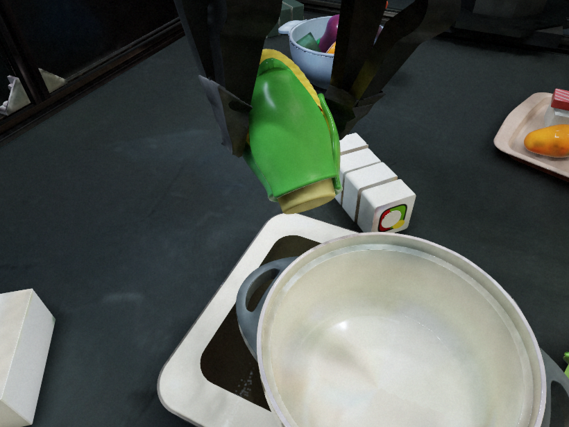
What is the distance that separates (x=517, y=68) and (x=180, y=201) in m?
0.470

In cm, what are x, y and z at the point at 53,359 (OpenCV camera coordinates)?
(-14.5, 9.1, 26.7)

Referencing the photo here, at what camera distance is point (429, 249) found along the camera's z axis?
210mm

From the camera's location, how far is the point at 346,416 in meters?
0.203

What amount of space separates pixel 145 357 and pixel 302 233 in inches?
5.09

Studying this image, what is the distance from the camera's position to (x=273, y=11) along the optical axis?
0.397 ft

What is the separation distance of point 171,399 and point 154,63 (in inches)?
18.72

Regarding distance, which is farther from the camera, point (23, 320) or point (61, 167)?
point (61, 167)

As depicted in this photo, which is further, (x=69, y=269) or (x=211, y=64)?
(x=69, y=269)

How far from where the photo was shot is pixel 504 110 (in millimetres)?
465

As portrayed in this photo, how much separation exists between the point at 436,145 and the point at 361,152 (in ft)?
0.380

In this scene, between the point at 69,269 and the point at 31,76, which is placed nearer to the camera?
the point at 69,269

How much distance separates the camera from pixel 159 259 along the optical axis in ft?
1.058

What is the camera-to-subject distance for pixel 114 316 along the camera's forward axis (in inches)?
11.33

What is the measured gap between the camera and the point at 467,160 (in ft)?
1.315

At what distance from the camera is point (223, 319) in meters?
0.247

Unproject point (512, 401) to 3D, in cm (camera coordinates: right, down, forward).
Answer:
(9.5, 7.8, 17.1)

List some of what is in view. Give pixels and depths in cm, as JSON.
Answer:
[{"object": "toy corn cob", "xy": [291, 150], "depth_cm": 16.3}, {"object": "white toy pot", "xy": [459, 369], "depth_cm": 21.7}, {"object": "white block", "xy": [384, 216], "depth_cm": 31.4}]
